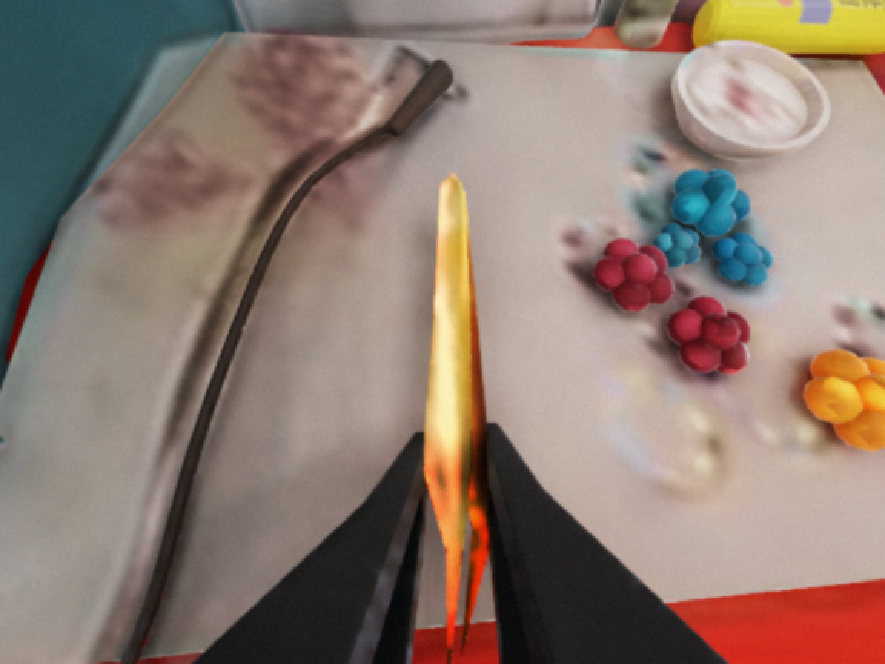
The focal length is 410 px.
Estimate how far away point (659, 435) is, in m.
0.133
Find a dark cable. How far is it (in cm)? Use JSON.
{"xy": [426, 92], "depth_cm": 17.7}
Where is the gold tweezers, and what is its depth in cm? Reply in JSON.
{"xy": [454, 444], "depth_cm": 10.0}
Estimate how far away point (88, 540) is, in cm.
11.8
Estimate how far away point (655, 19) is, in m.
0.199
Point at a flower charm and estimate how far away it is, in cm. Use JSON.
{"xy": [873, 403], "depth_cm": 12.4}
